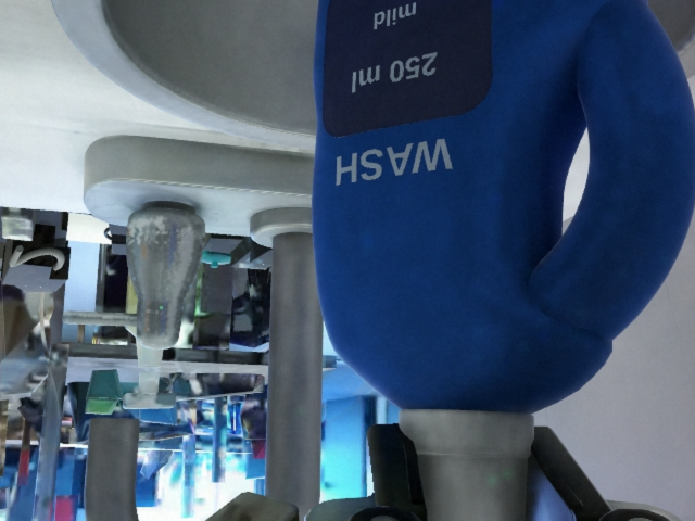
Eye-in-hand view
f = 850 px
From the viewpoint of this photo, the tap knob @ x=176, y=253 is 290 mm away.
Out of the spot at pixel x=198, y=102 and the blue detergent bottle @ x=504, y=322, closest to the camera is the blue detergent bottle @ x=504, y=322.
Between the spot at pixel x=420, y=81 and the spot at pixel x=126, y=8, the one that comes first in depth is the spot at pixel x=420, y=81.
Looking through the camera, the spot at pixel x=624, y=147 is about 145 mm away.
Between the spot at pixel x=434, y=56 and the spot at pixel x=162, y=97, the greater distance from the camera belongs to the spot at pixel x=162, y=97.
